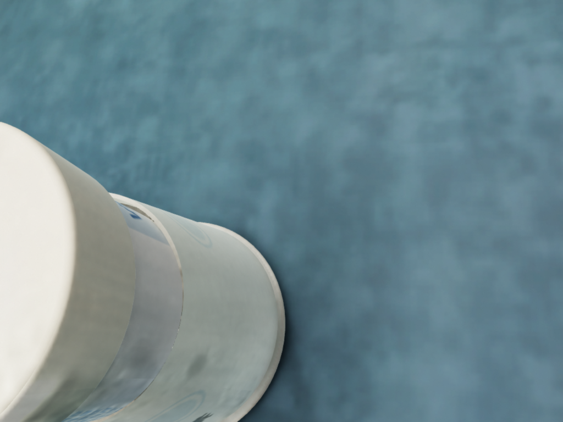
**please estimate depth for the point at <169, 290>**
Its depth is about 108 mm.

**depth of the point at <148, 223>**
The depth is 116 mm.

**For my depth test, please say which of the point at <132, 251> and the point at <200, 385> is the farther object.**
The farther one is the point at <200, 385>.

